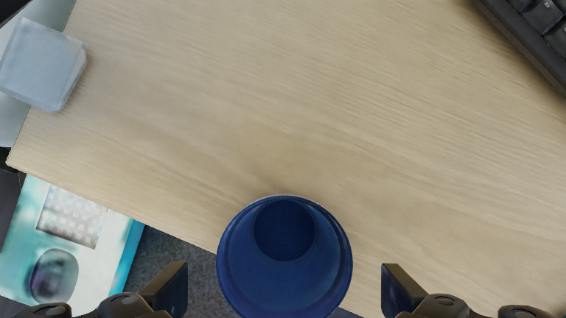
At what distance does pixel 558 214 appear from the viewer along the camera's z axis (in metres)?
0.256

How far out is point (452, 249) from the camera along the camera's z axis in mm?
256

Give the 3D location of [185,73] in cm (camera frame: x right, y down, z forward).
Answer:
(-7.9, -7.0, 25.7)

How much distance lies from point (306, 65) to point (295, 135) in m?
0.058

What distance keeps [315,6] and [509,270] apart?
0.266 m

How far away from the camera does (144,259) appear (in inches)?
18.13

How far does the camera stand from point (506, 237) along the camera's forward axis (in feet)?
0.840

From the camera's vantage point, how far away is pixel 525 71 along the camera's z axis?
256 mm

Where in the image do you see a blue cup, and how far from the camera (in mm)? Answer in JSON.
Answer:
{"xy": [270, 260], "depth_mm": 253}

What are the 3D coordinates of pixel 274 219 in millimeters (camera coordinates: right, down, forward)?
(-7, 49, 254)

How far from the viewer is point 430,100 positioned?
0.256 m

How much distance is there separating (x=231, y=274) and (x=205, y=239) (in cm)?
7.6

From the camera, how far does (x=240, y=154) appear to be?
0.843 ft

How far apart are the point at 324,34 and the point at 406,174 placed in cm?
13.2

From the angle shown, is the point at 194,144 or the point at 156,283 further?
the point at 194,144

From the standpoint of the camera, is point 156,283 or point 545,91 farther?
point 545,91

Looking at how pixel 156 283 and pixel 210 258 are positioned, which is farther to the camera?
pixel 210 258

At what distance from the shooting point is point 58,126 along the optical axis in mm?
258
